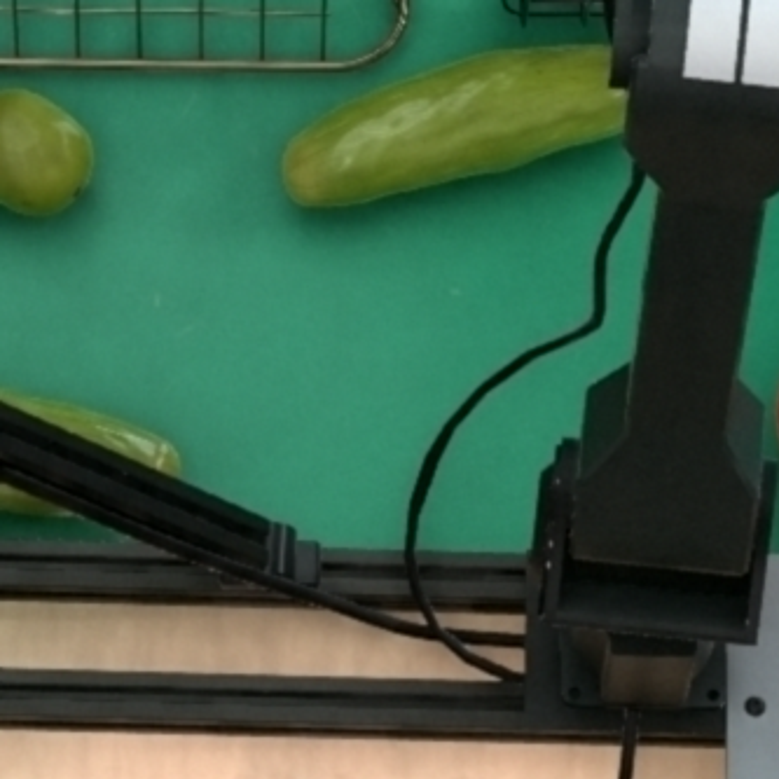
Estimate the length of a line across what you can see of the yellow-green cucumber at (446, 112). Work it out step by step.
Real span ≈ 4.6 cm
Edge pixels: (432, 68), (466, 175)
Apparent span = √((466 − 432)² + (175 − 68)²) = 112 px
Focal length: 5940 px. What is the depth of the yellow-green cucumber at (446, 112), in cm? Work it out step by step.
Depth = focal length × real span ÷ apparent span = 5940 × 4.6 ÷ 112 = 244.0 cm
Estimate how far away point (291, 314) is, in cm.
242.2
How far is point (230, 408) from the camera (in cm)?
240.5
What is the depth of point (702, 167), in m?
2.073
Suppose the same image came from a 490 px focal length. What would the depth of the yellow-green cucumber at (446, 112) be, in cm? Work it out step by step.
Depth = focal length × real span ÷ apparent span = 490 × 4.6 ÷ 112 = 20.1 cm
